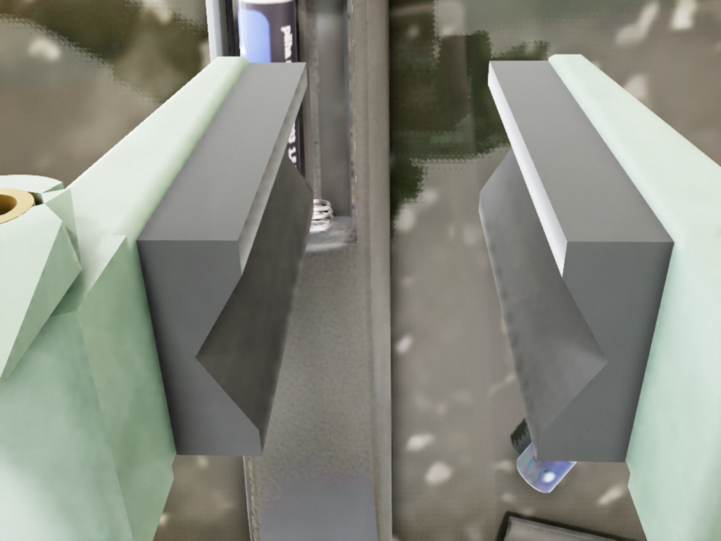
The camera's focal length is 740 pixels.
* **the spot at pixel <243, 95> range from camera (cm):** 8.4
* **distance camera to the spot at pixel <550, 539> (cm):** 18.2
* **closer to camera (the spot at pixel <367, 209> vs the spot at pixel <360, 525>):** spot at pixel <367, 209>
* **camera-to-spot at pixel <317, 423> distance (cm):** 16.4
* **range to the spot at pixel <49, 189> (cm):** 4.8
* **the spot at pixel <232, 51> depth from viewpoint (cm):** 13.7
